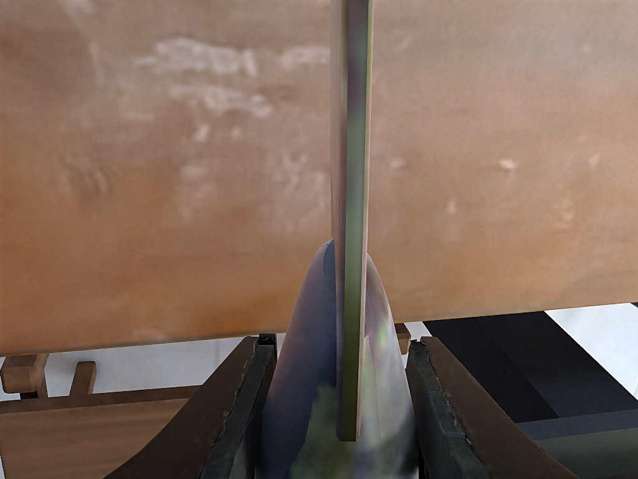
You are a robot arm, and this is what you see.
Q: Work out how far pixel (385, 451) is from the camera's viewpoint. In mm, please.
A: 64 mm
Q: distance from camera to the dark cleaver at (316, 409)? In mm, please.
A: 59 mm
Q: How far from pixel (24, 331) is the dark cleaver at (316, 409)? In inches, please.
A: 7.4 in
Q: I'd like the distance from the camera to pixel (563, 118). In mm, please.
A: 227 mm
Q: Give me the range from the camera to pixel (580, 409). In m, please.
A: 0.333 m
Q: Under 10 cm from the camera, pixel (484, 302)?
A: nope
